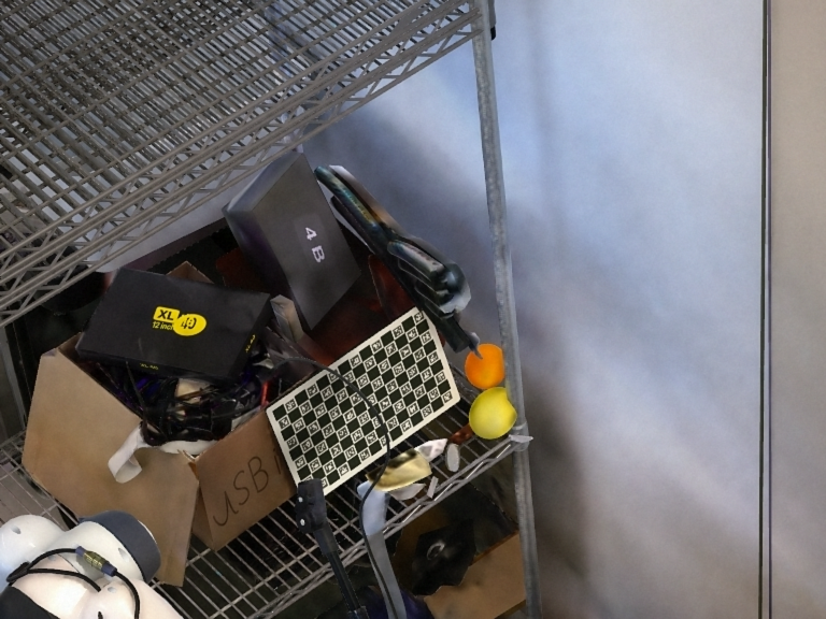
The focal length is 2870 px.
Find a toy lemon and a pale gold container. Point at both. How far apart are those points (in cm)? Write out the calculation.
Toy lemon: pixel (495, 416), depth ~ 427.4 cm
Pale gold container: pixel (400, 480), depth ~ 424.1 cm
Gap in the image plane ~ 17.0 cm
Depth gap = 427.4 - 424.1 = 3.3 cm
Distance = sqrt(gap in the image plane**2 + depth gap**2) = sqrt(17.0**2 + 3.3**2) = 17.3 cm
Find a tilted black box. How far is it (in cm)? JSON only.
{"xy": [267, 231], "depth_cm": 424.2}
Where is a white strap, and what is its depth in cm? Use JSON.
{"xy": [126, 460], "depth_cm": 411.1}
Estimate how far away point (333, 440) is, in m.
4.21
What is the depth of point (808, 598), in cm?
409.8
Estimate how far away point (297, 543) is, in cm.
421.9
